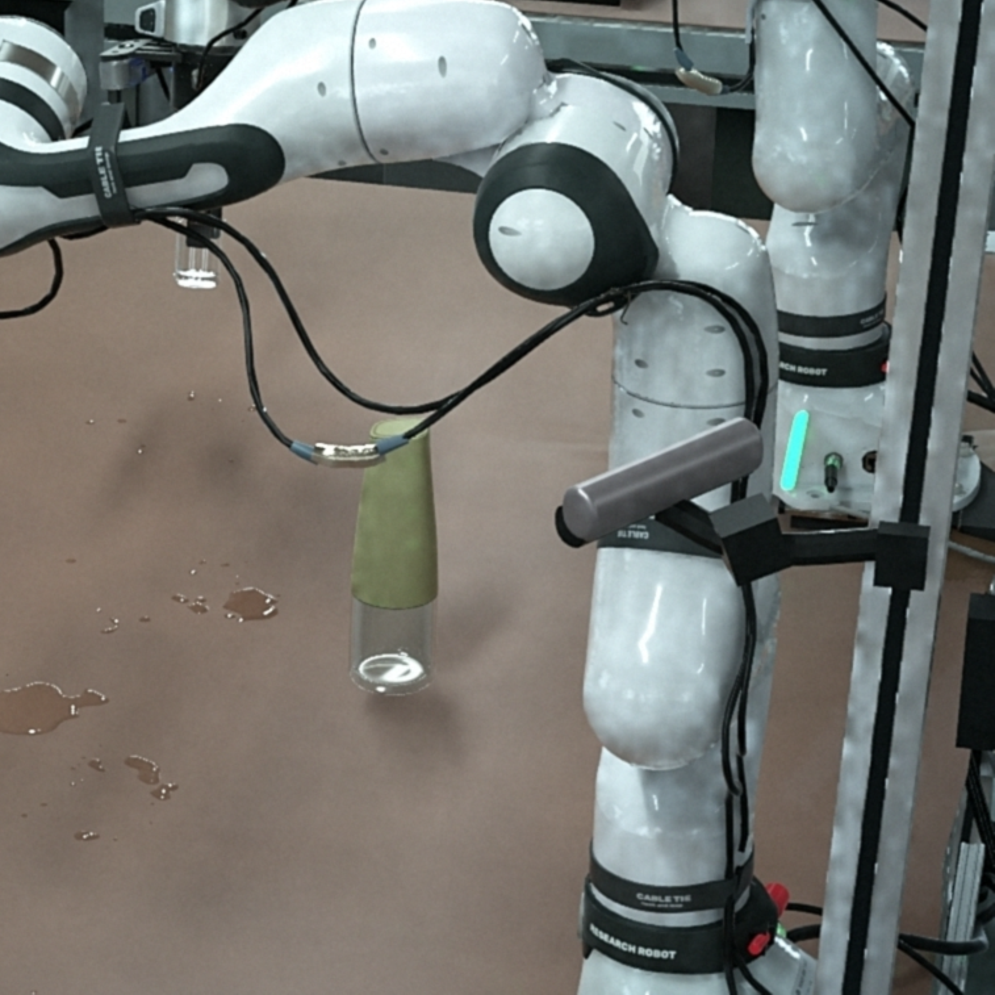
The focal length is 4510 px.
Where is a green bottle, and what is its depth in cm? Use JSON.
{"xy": [405, 517], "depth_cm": 369.0}
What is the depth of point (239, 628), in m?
3.859
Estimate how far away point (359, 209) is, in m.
4.772
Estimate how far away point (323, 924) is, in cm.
340.6
